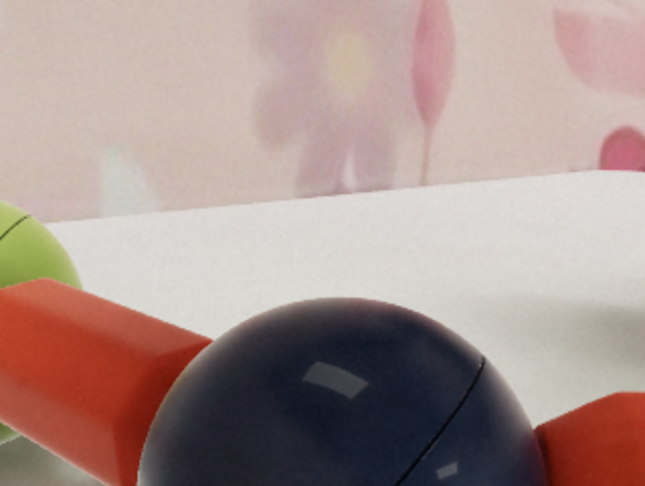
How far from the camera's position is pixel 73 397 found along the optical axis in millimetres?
139

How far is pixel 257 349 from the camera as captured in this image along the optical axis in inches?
4.37

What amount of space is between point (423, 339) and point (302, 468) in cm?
1.6

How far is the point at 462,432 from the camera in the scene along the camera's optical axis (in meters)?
0.11

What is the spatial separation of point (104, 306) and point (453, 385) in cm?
5.5

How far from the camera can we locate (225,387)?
109 millimetres

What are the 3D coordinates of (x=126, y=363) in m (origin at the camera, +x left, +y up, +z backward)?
(0.019, -0.012, -0.136)

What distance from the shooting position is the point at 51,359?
14.6 cm

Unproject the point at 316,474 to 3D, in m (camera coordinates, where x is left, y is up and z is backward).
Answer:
(0.000, -0.017, -0.103)

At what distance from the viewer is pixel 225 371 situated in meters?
0.11

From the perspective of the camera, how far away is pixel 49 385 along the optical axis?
144mm

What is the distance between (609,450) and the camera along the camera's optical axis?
11.4cm

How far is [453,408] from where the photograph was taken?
0.353 feet

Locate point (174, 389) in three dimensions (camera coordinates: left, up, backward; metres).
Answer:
(0.012, -0.012, -0.115)
